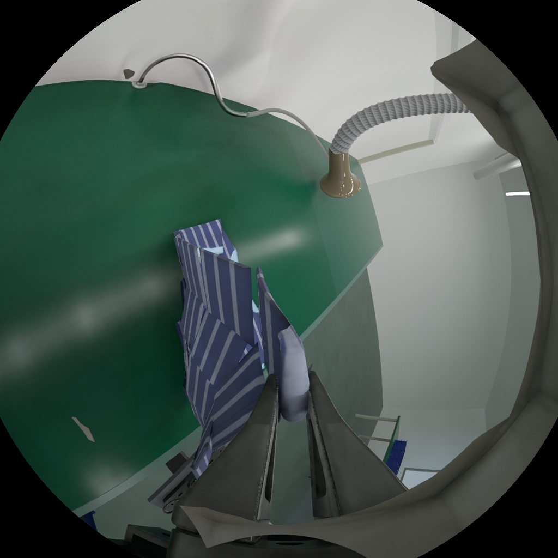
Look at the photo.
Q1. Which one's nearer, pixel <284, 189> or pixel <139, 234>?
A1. pixel <139, 234>

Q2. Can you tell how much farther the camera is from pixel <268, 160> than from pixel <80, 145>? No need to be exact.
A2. 0.40 metres

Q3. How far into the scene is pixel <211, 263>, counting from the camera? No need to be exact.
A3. 0.19 metres

